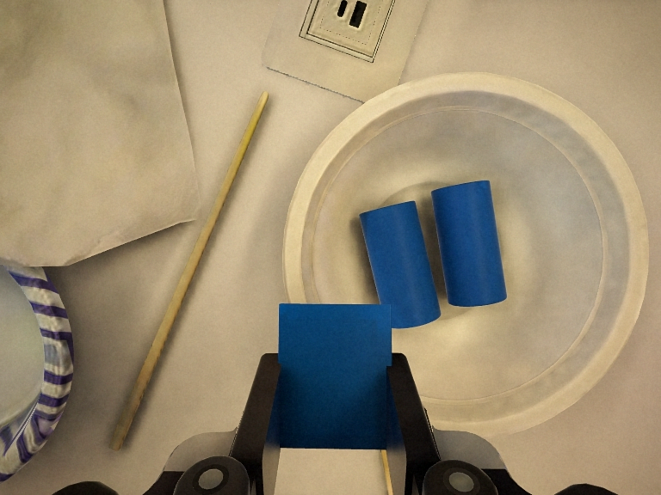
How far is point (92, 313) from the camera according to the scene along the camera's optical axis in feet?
0.726

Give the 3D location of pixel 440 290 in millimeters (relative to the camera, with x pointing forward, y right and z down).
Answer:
(215, 61, 24)

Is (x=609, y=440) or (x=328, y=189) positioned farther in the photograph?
(x=609, y=440)

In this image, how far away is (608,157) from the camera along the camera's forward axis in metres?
0.161

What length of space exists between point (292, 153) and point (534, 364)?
0.164m

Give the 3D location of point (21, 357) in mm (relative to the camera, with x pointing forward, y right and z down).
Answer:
(219, -175, 63)

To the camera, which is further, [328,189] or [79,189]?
[79,189]

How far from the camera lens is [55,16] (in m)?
0.206

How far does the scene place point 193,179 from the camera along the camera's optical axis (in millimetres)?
218

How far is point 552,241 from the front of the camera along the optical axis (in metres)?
0.199

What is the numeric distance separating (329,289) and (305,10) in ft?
0.506

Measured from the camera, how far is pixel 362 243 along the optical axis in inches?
8.44

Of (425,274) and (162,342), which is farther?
(162,342)

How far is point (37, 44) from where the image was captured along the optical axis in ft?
0.660

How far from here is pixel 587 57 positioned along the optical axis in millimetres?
220

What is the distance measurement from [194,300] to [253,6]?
169 mm

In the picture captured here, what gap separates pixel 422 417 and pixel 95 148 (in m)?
0.203

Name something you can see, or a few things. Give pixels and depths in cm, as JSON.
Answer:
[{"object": "wooden chopstick", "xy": [211, 221], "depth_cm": 21.5}, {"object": "small blue block", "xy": [314, 381], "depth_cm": 9.9}, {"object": "blue cylinder", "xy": [478, 244], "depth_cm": 18.6}]
